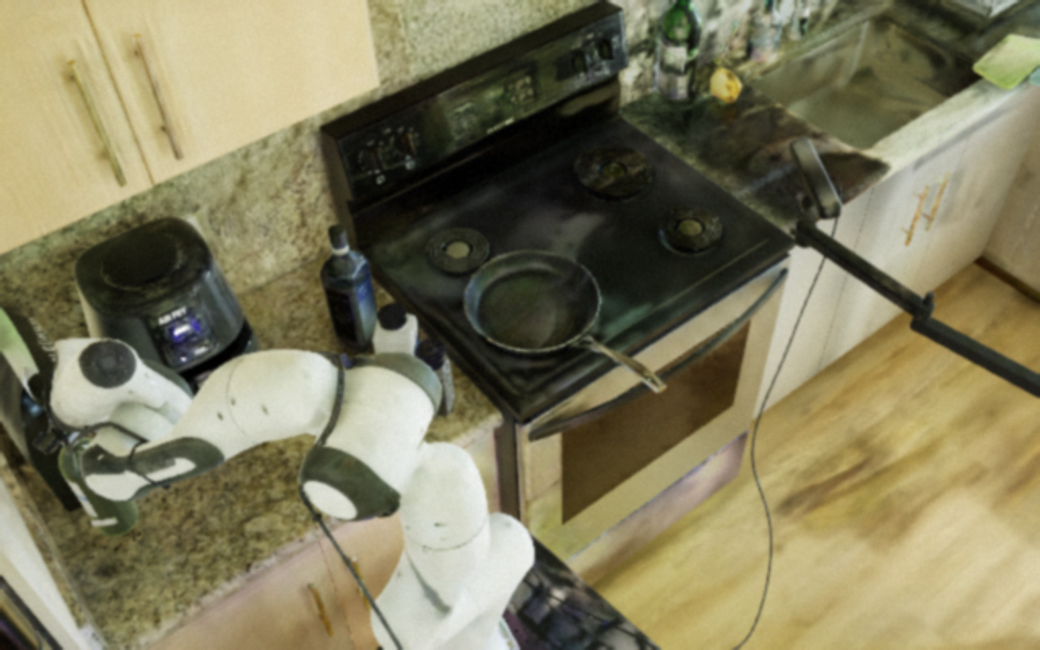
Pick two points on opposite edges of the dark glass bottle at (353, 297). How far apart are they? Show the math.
Real span ≈ 9.6 cm
Endpoints: (326, 304), (374, 292)
Span in pixels = √((374 - 326)² + (304 - 292)²) = 49 px
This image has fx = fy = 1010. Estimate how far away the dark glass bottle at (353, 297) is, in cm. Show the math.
Distance from the camera = focal length × real span / span in pixels = 1010 × 9.6 / 49 = 197.9 cm
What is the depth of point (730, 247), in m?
2.195
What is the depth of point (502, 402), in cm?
194.0
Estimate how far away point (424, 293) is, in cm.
212.7
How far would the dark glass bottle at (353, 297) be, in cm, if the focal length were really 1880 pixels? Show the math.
Distance from the camera = focal length × real span / span in pixels = 1880 × 9.6 / 49 = 368.3 cm
